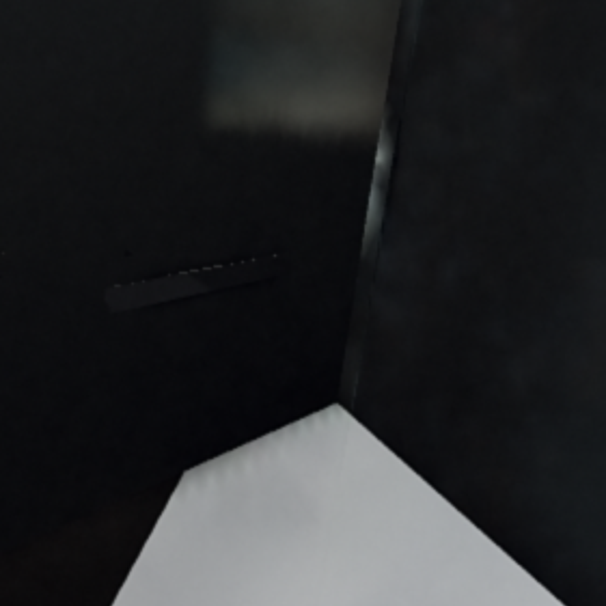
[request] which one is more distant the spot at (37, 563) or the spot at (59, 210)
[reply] the spot at (37, 563)
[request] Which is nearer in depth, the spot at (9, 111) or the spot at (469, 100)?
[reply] the spot at (9, 111)
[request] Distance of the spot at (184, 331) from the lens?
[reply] approx. 2.06 m
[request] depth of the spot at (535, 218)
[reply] approx. 1.79 m
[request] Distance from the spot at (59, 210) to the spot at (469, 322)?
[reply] approx. 1.57 m
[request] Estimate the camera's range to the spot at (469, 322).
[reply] approx. 2.12 m
